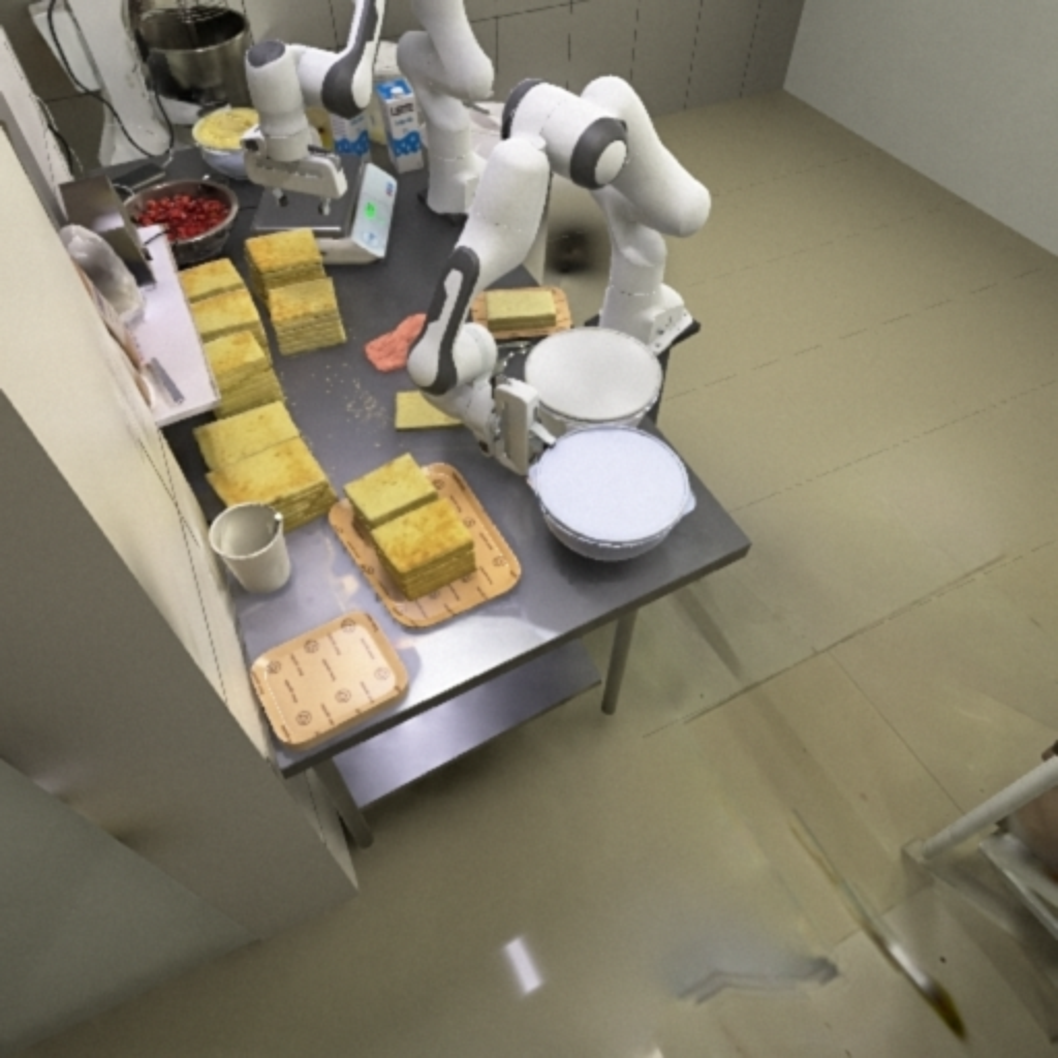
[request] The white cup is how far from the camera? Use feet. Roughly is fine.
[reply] 4 ft, roughly.
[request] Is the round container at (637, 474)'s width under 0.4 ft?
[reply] No.
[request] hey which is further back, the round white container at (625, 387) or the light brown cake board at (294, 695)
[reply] The farther one is the round white container.
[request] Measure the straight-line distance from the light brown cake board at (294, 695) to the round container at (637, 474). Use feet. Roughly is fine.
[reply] About 2 ft apart.
